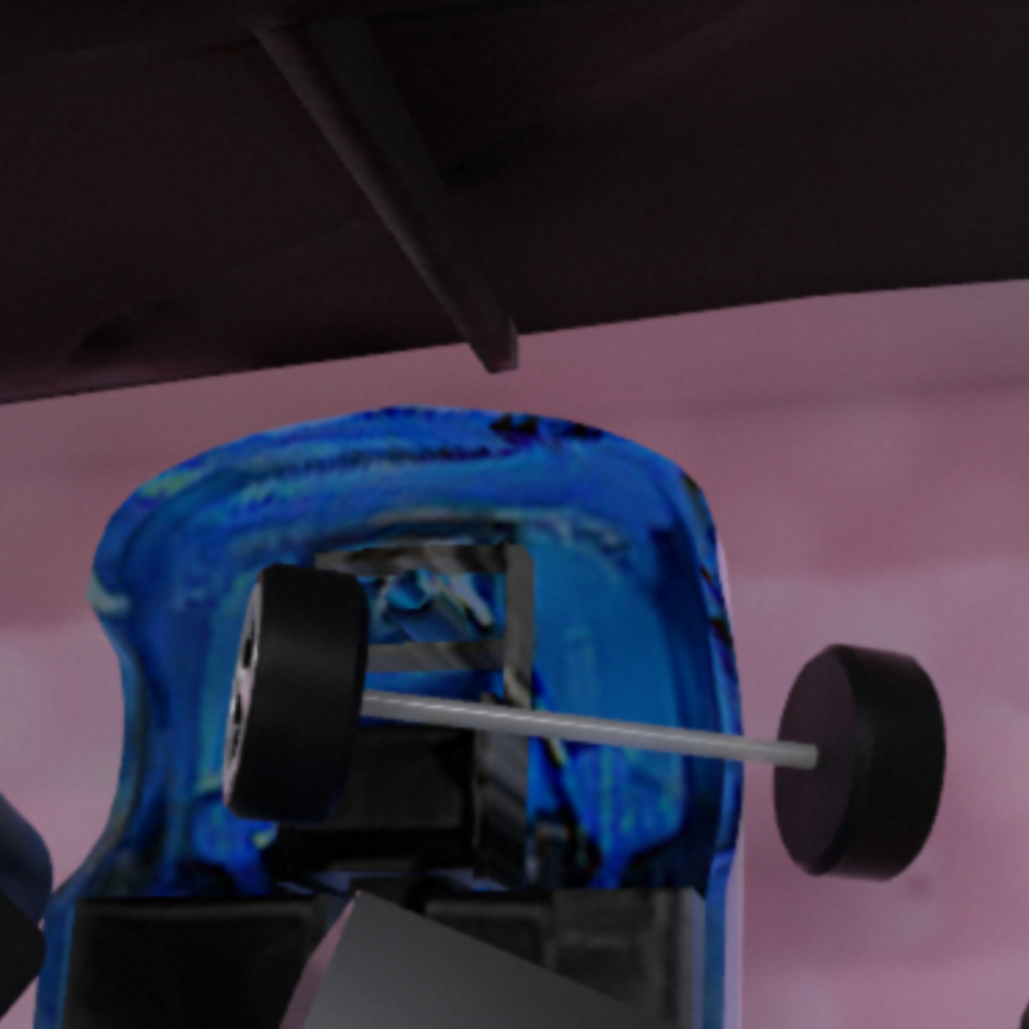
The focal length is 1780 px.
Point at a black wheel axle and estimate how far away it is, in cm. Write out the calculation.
Location: (875, 728)
Opposite edges: (233, 686), (942, 788)
Apparent size = sqrt((942 - 233)^2 + (788 - 686)^2) = 716 px
Real size: about 5.7 cm
Depth = focal length * real size / apparent size = 1780 * 5.7 / 716 = 14.2 cm
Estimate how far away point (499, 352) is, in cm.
17.7
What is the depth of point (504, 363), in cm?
18.1
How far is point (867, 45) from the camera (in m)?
0.14
